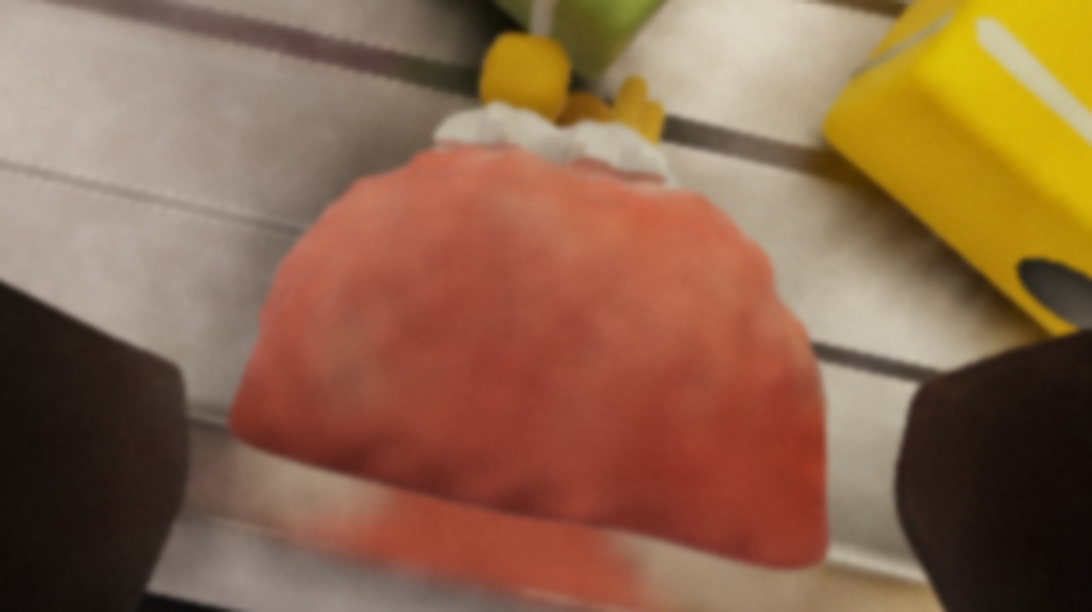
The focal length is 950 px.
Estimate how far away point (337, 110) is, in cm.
11.8
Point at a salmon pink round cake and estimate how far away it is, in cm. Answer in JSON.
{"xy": [642, 351], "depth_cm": 7.1}
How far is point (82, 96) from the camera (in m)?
0.12
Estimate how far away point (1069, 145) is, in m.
0.09
